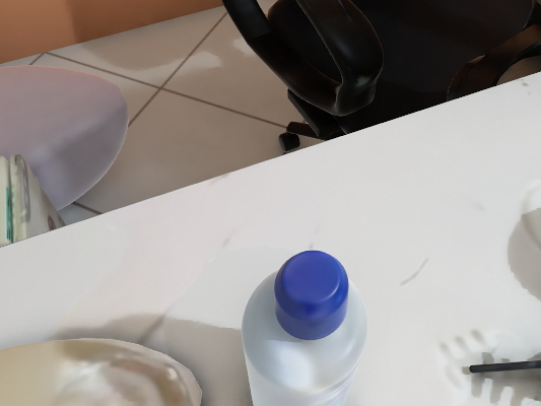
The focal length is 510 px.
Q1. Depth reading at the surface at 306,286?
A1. roughly 139 millimeters

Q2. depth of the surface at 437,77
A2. roughly 806 millimeters

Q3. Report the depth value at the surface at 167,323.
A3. roughly 250 millimeters

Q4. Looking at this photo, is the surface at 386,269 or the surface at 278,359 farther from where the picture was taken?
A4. the surface at 386,269

